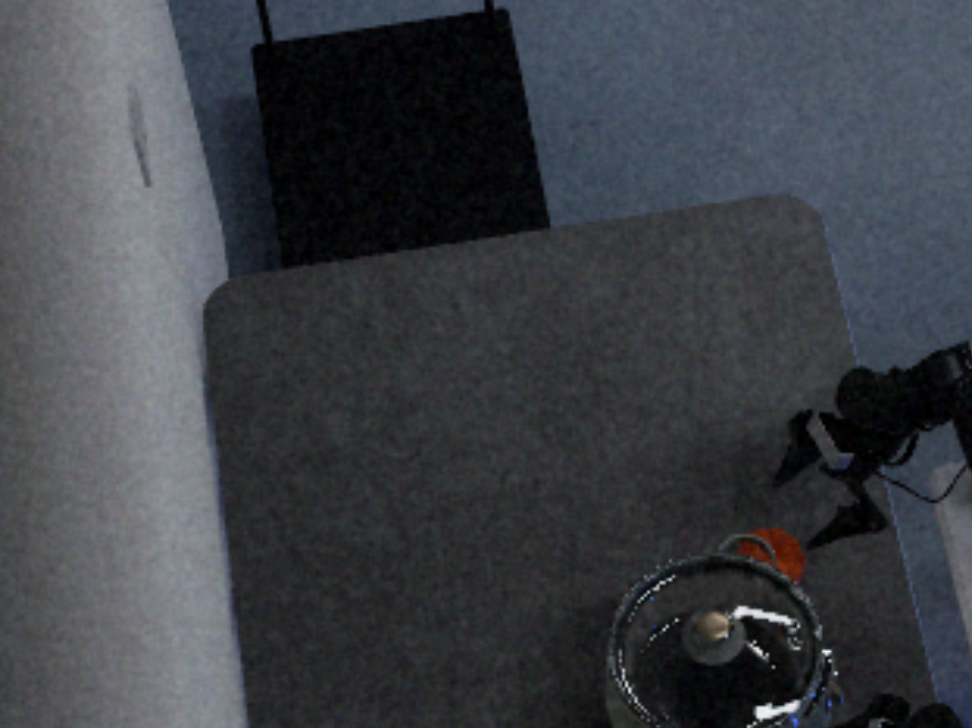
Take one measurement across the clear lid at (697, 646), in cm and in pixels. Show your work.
Real size ≈ 23.6 cm
Edges: (606, 646), (821, 646)
Size in the image = 821 - 606 = 215 px
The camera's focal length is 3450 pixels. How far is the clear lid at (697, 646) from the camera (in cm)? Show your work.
Depth = focal length * real size / size in the image = 3450 * 23.6 / 215 = 378.7 cm
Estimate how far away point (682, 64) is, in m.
5.299
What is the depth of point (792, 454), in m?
3.911
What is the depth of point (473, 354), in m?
4.137
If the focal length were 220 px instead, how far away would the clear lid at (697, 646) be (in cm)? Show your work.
Depth = focal length * real size / size in the image = 220 * 23.6 / 215 = 24.1 cm
